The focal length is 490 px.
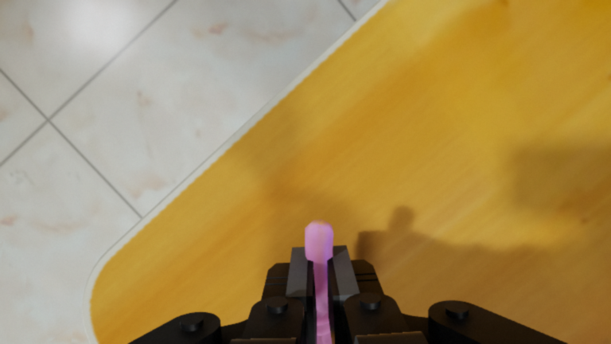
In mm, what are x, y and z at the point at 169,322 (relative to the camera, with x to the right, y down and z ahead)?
(-30, 33, 107)

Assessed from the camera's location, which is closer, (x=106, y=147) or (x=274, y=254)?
(x=274, y=254)

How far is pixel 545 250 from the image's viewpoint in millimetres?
200

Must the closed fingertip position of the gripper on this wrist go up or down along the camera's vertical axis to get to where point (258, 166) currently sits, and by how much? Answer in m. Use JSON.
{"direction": "up", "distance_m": 0.037}

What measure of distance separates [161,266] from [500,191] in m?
0.14

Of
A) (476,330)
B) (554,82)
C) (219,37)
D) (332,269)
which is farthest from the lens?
(219,37)

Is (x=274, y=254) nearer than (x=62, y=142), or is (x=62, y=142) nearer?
(x=274, y=254)

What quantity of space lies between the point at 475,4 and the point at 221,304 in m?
0.15

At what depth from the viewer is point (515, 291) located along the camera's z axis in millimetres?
203

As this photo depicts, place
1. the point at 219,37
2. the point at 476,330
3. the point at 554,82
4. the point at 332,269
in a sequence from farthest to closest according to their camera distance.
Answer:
the point at 219,37
the point at 554,82
the point at 332,269
the point at 476,330

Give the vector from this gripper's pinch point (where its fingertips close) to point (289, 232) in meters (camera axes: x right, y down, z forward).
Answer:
(-0.011, -0.010, 0.048)

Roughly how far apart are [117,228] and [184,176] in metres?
0.12

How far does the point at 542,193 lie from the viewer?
0.640ft

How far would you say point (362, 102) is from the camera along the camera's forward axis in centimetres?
18.8

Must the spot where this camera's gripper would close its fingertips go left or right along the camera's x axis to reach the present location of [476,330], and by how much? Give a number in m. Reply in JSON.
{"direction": "right", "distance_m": 0.029}

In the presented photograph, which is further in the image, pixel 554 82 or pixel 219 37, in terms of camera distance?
pixel 219 37

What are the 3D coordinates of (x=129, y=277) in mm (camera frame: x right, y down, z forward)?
(-72, 43, 200)

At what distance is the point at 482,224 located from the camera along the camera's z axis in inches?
7.77

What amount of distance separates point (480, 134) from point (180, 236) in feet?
0.41

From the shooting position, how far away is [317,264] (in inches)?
5.50

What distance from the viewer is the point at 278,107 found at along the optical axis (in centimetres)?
18.8

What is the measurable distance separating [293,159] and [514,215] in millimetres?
91

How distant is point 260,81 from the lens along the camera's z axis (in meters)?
0.65

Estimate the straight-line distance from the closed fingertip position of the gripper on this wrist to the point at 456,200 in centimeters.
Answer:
7.5

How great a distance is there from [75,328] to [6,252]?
0.14m

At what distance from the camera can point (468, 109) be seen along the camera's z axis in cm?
18.9

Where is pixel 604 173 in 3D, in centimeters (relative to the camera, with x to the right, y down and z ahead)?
(11.8, 0.0, 19.4)
